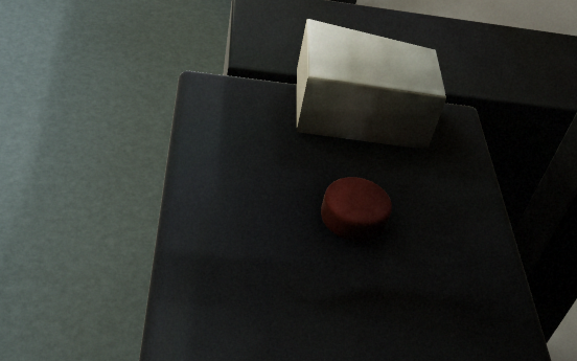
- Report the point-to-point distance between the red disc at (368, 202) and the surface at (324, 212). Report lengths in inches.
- 1.2 inches.
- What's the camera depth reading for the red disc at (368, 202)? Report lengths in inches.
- 21.0 inches.
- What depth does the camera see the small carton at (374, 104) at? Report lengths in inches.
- 23.2 inches.
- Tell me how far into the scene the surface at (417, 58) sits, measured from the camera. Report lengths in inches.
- 24.2 inches.
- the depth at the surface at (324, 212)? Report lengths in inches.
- 21.1 inches.
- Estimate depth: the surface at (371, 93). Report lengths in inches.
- 22.9 inches.
